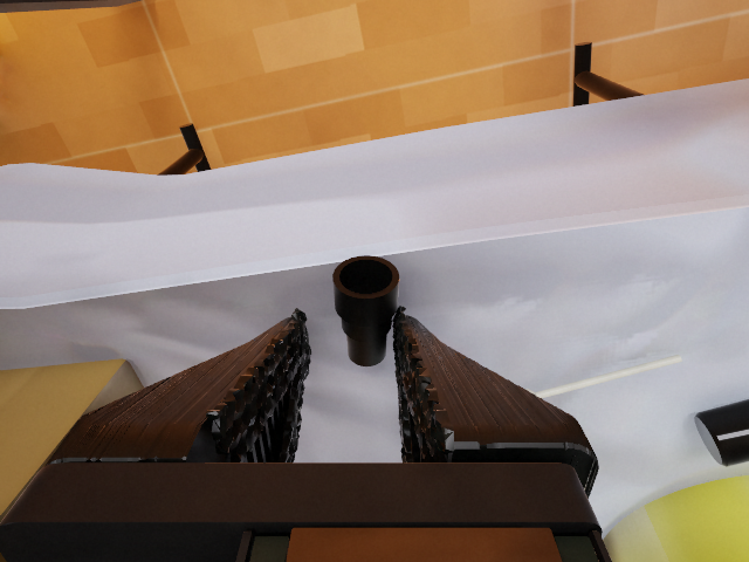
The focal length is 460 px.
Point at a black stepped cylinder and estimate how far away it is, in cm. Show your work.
Pixel: (352, 279)
Edge pixels: (365, 255), (365, 366)
Apparent size = 366 - 255 = 111 px
True size: about 3.4 cm
Depth = focal length * true size / apparent size = 460 * 3.4 / 111 = 14.1 cm
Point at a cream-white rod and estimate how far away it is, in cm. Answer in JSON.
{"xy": [599, 379], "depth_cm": 15.0}
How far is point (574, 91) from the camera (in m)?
0.590
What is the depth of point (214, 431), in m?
0.067
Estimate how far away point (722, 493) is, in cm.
17.4
